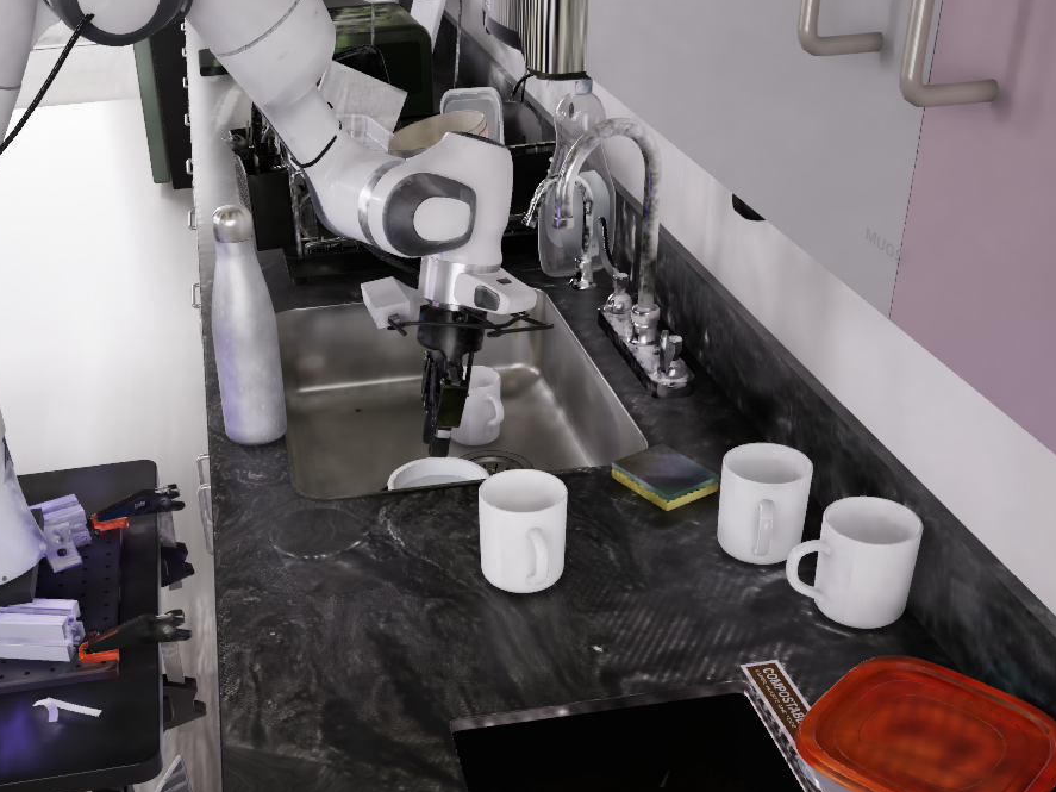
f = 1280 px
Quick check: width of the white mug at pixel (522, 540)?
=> I'd estimate 76mm.
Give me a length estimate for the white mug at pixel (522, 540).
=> I make the white mug at pixel (522, 540) about 114mm.
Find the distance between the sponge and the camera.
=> Somewhere near 1267mm.
